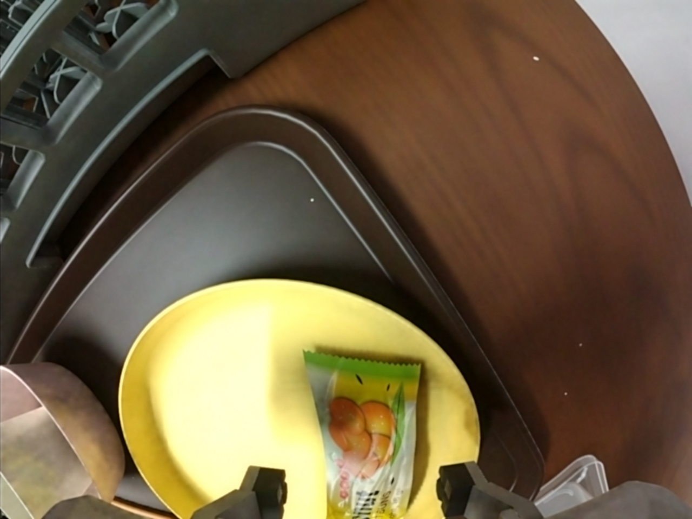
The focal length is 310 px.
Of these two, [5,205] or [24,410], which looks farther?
[24,410]

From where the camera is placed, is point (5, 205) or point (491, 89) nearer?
point (5, 205)

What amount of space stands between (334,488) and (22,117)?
258 mm

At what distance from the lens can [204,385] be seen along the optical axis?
14.1 centimetres

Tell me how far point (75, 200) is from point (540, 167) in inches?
10.36

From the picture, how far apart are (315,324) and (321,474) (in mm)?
89

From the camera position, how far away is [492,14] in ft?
0.45

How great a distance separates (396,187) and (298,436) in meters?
0.13

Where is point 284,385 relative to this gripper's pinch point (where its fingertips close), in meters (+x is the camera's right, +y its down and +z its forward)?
(-0.037, -0.030, 0.033)

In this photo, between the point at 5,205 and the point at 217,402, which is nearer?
the point at 5,205

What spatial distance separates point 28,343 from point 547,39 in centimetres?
40.3

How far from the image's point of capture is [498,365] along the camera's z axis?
0.487 ft

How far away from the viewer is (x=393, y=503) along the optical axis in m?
0.12

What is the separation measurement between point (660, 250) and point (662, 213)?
1.06 inches

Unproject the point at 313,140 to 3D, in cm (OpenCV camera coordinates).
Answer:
(-1.4, -5.0, 12.5)

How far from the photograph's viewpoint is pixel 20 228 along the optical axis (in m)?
0.09

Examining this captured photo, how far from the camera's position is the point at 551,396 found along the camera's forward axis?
150 millimetres

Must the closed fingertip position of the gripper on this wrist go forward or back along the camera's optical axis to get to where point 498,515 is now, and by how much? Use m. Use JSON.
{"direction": "back", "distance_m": 0.032}

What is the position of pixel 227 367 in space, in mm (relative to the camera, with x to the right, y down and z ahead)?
(-58, 53, 140)

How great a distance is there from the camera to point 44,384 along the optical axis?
10.7cm

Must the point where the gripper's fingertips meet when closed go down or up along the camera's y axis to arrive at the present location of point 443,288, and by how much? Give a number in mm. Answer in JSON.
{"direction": "up", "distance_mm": 76}

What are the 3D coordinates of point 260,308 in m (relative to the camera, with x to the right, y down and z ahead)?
(-0.038, 0.022, 0.137)

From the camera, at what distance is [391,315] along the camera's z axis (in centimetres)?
11.7

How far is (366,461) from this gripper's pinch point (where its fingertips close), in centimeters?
2.6

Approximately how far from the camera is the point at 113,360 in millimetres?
143
